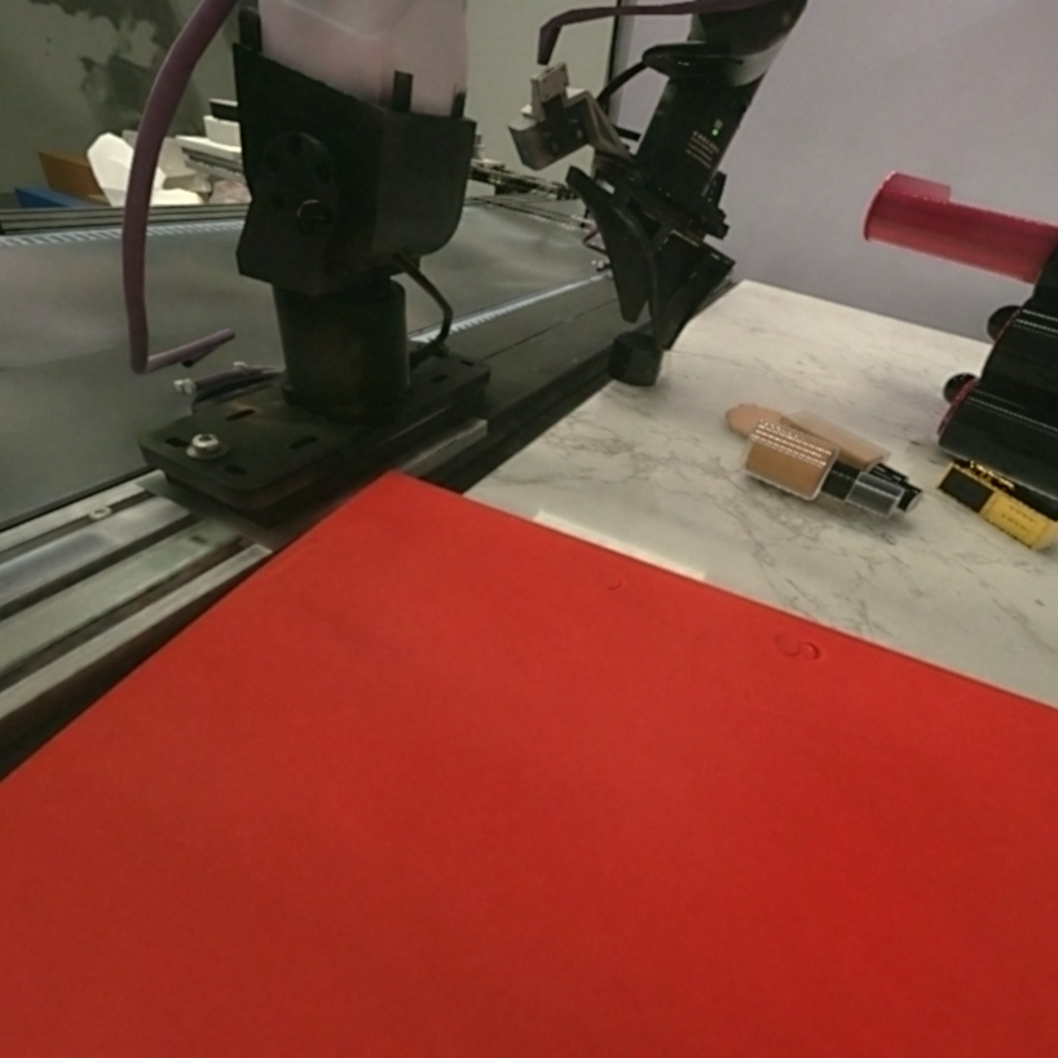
**Question:** What's the depth of the brown foundation bottle at x=781, y=450 in this frame (cm)?
**Answer:** 34.6 centimetres

**Question:** Do you know how wide the brown foundation bottle at x=781, y=450 is (cm)?
**Answer:** 3.6 centimetres

**Question:** How long is the brown foundation bottle at x=781, y=450 please (cm)?
**Answer:** 7.0 centimetres

